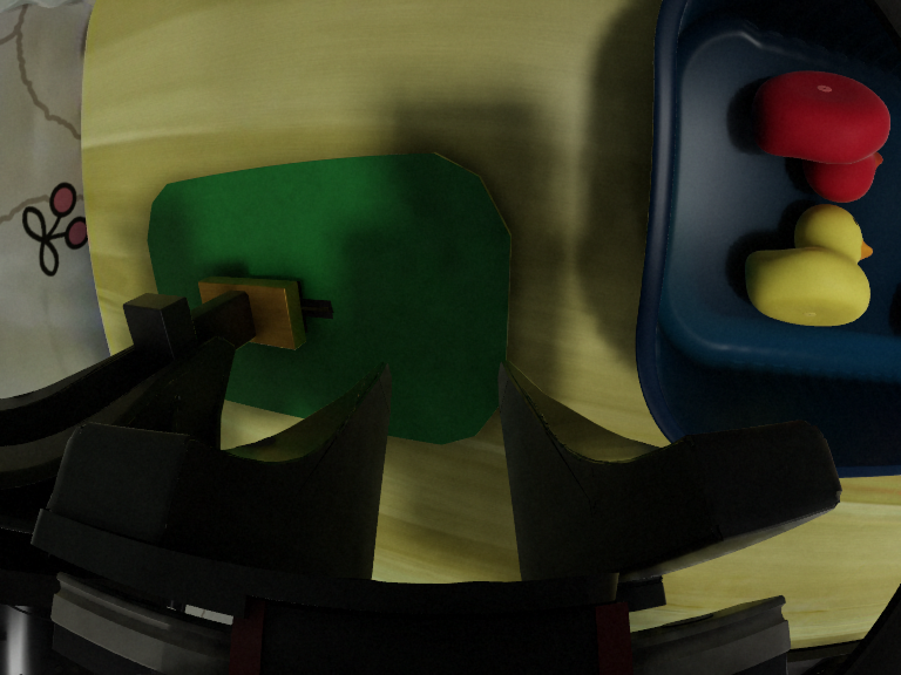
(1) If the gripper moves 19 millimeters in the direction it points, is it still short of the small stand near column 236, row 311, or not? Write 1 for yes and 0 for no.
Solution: 1
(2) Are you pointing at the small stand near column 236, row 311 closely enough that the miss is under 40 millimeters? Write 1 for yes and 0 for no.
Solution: 0
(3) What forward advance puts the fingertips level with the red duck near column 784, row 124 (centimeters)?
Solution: 1.9 centimeters
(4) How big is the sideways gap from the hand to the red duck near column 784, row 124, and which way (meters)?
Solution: 0.099 meters right
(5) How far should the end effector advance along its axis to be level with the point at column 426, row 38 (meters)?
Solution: 0.087 meters
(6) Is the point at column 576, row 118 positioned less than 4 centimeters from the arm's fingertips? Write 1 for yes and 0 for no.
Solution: 0
